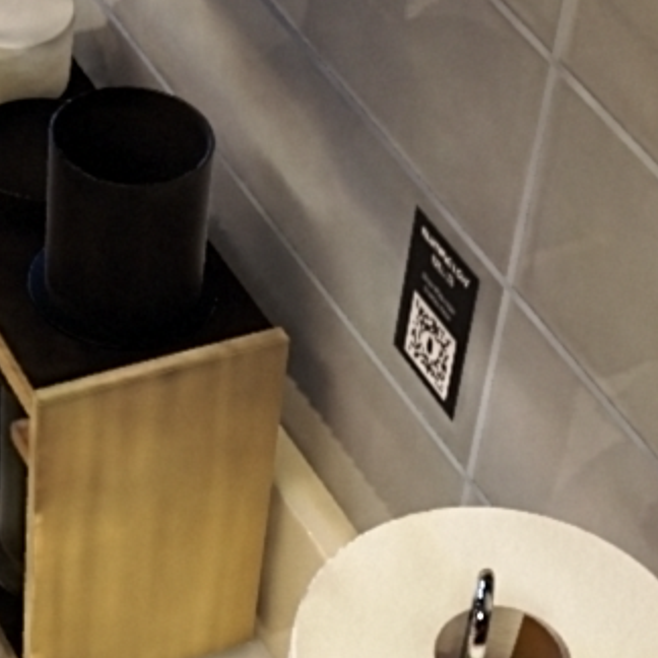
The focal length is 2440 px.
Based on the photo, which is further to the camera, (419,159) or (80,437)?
(80,437)

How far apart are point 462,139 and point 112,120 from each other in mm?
190

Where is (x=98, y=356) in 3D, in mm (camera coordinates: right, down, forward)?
(-98, 12, 1043)

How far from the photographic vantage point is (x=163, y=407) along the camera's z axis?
3.436ft

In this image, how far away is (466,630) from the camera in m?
0.778

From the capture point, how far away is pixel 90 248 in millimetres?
1023

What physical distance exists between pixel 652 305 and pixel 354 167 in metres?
0.212

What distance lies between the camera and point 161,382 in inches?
40.81

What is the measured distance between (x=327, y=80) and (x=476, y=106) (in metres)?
0.119

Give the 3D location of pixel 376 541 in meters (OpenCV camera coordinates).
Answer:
(0.016, 0.069, 0.797)

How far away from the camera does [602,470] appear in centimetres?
90.1

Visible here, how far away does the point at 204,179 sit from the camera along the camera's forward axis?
1.020 meters

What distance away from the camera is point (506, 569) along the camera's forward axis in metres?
0.794

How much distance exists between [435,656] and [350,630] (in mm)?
33

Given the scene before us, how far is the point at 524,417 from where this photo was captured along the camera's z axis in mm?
944
